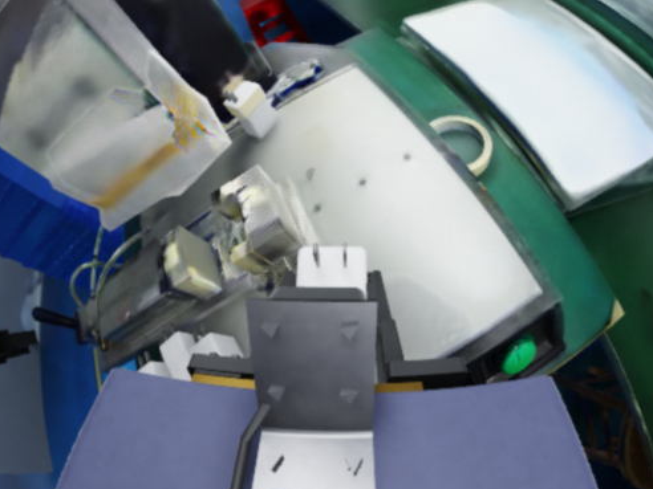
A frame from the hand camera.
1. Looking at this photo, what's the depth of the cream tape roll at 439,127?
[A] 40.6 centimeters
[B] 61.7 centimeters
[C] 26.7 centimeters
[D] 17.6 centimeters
A
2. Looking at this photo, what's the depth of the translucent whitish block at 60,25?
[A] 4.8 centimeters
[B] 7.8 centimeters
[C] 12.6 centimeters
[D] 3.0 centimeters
B
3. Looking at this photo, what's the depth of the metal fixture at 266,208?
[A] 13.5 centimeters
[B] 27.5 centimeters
B
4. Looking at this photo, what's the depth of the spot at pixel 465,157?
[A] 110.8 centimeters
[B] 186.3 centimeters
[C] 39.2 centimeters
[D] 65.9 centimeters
C
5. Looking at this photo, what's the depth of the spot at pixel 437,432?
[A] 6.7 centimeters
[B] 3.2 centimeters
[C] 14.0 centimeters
A
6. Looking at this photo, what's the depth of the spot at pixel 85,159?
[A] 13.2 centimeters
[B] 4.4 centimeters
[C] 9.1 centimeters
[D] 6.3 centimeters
A
